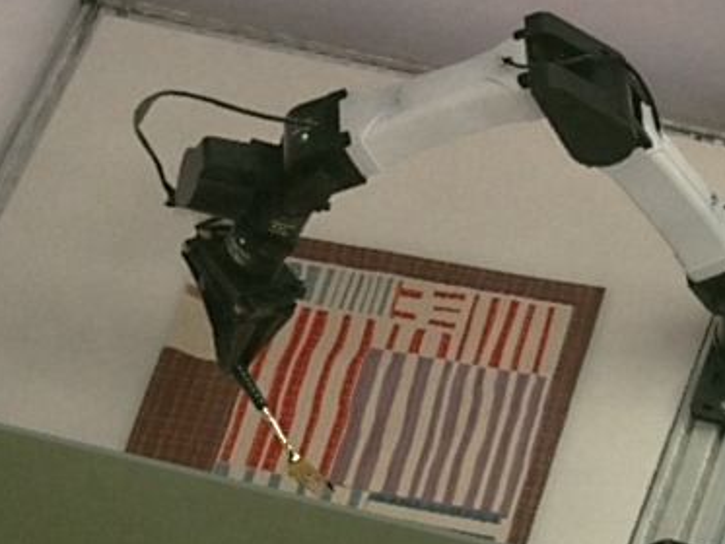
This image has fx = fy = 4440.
<question>What's the distance from my viewpoint to the surface at <619, 276>? Roughly is fine.</question>
<answer>roughly 4.3 m</answer>
<question>what depth is the surface at <123, 72> at
Roughly is fine.</question>
<answer>roughly 4.5 m</answer>
<question>Looking at this photo, what's the depth of the surface at <556, 420>? Roughly is fine.</question>
<answer>roughly 4.1 m</answer>
<question>Depth reading at the surface at <102, 375>? Roughly is fine.</question>
<answer>roughly 4.2 m</answer>
<question>How far away does the surface at <26, 253> sit from the point where this was shot? Roughly is fine.</question>
<answer>roughly 4.3 m</answer>
<question>I need to know if the surface at <168, 434> is closer than 2.4 m to the camera. Return a boolean.</question>
<answer>false</answer>
